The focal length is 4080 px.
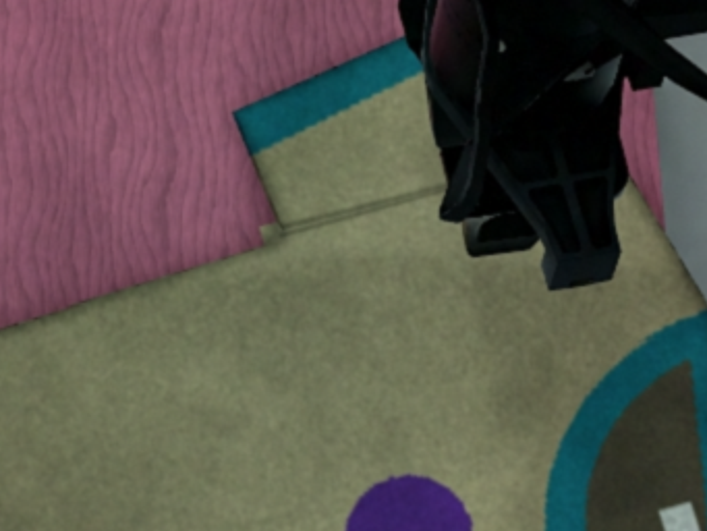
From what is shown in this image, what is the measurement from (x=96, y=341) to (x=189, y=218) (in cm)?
5.7

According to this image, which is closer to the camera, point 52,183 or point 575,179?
point 575,179

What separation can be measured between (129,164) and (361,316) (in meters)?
0.102

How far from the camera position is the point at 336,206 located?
1470 mm

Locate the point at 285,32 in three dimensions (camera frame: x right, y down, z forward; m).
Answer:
(-0.025, -0.085, 1.493)

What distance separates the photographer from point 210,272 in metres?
1.464

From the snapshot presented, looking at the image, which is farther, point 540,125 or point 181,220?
point 181,220

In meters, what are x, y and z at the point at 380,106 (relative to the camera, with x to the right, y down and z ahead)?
(0.010, -0.057, 1.480)

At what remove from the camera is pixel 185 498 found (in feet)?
4.732

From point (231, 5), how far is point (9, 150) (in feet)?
0.320

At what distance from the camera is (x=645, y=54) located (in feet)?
3.669

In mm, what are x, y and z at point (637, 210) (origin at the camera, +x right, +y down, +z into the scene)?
(102, -20, 1470)

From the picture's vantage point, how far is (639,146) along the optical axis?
1.481m

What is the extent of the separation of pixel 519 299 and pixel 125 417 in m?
0.147

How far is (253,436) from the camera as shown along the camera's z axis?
1448 millimetres

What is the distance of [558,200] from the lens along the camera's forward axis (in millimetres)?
1208

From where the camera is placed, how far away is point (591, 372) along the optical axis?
1454mm

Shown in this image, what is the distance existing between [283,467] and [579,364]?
0.367 ft

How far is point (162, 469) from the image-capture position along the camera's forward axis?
144.5 cm

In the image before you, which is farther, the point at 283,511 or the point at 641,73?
the point at 283,511

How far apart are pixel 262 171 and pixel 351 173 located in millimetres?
32
